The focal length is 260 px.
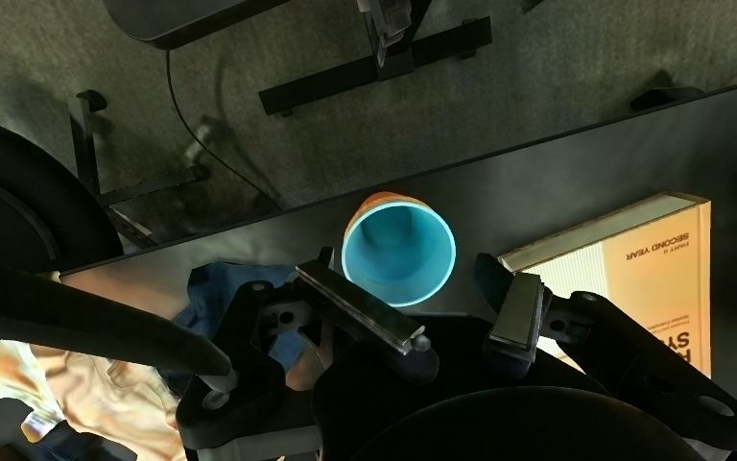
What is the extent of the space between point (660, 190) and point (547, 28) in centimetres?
88.8

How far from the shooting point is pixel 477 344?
0.279 ft

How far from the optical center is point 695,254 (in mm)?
253

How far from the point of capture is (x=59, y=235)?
0.543 m

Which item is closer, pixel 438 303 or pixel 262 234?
pixel 262 234

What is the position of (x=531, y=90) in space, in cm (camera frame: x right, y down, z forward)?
(57.2, -49.1, 90.4)

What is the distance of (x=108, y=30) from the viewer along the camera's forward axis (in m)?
0.807

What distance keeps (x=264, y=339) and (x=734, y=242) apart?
1.665 feet

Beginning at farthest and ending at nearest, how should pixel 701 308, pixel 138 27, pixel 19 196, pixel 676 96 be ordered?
pixel 676 96, pixel 19 196, pixel 701 308, pixel 138 27

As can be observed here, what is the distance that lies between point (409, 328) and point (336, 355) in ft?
0.122

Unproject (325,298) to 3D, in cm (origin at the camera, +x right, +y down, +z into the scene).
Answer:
(-1.6, 2.5, 9.5)

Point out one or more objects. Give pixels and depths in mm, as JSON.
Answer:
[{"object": "blue cup", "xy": [382, 264], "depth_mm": 232}]

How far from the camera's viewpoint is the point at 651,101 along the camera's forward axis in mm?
855

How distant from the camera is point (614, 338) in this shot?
3.63 inches

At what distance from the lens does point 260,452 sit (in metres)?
0.063

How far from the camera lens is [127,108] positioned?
87.8 centimetres

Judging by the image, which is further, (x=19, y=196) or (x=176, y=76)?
(x=176, y=76)

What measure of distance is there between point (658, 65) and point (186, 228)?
5.983 feet
